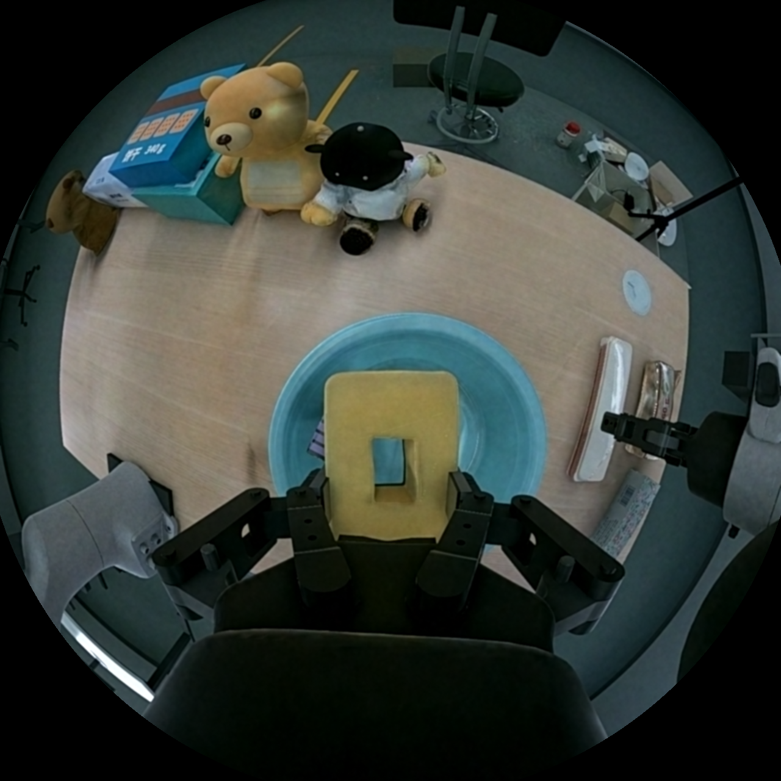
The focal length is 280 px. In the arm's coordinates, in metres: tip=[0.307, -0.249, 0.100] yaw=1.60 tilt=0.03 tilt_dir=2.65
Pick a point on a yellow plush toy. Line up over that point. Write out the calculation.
Yellow plush toy: pixel (270, 181)
Going straight down, the gripper lands at: (392, 423)
Error right in the picture: about -0.116 m
Error up in the picture: about 0.236 m
Picture right, in the arm's axes = (cos(yaw), sin(yaw)) = (cos(1.60), sin(1.60)) = (-0.029, 1.000)
Picture up, in the arm's axes = (-sin(yaw), cos(yaw)) = (-1.000, -0.029)
Move = error right * picture right + error up * picture up = -0.116 * (-0.029, 1.000) + 0.236 * (-1.000, -0.029) = (-0.233, -0.123) m
Goal = tip + move = (0.307, -0.249) + (-0.233, -0.123) = (0.074, -0.372) m
Distance to move = sqrt((-0.233)^2 + (-0.123)^2) = 0.263 m
Lined up before the move (within 0.02 m)? 0.263 >= 0.02, so no
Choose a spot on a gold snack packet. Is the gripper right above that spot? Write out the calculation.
Gold snack packet: pixel (653, 396)
Going straight down, the gripper lands at: (392, 423)
Error right in the picture: about 0.356 m
Error up in the picture: about 0.035 m
Picture right, in the arm's axes = (cos(yaw), sin(yaw)) = (cos(1.60), sin(1.60)) = (-0.029, 1.000)
Picture up, in the arm's axes = (-sin(yaw), cos(yaw)) = (-1.000, -0.029)
Move = error right * picture right + error up * picture up = 0.356 * (-0.029, 1.000) + 0.035 * (-1.000, -0.029) = (-0.045, 0.355) m
Goal = tip + move = (0.307, -0.249) + (-0.045, 0.355) = (0.262, 0.106) m
Distance to move = sqrt((-0.045)^2 + 0.355^2) = 0.358 m
Lined up (within 0.02 m)? 0.358 >= 0.02, so no
